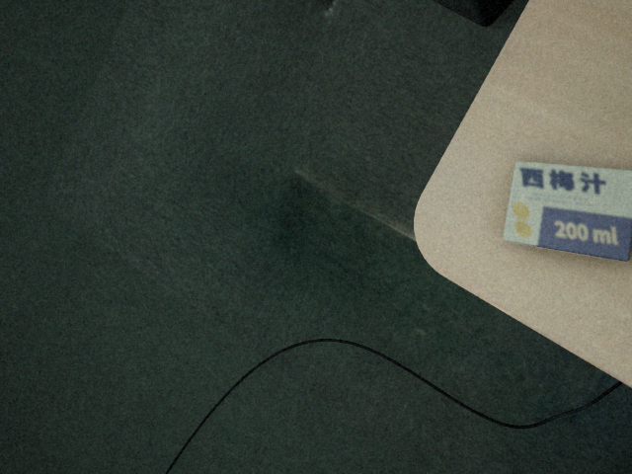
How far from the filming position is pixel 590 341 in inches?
17.76

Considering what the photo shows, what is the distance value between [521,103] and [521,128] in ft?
0.068

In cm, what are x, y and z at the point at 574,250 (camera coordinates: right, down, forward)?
(18.5, 1.0, 42.7)

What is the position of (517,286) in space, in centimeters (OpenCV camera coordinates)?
(16.0, 4.0, 47.3)

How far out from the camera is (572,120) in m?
0.463

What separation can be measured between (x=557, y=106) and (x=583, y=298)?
151 millimetres

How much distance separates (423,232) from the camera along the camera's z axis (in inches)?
19.82

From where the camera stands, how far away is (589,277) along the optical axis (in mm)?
453

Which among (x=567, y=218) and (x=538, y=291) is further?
(x=538, y=291)

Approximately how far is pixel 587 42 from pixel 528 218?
0.148 m

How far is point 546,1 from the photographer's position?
0.475 m

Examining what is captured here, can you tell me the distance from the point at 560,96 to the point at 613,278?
147mm

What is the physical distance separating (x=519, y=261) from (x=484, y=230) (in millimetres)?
37

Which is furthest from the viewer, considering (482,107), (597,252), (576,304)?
(482,107)

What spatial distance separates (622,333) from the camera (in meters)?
0.443

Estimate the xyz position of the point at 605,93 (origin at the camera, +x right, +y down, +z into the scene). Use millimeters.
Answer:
(221, -110, 455)

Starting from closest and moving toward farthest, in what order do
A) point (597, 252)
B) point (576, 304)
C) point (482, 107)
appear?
point (597, 252) → point (576, 304) → point (482, 107)

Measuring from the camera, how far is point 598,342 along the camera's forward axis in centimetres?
44.9

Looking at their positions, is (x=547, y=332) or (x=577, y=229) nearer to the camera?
(x=577, y=229)

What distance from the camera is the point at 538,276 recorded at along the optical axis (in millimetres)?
467

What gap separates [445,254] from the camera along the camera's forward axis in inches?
19.50

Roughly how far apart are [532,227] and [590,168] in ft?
0.187

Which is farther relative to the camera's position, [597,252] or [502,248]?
[502,248]
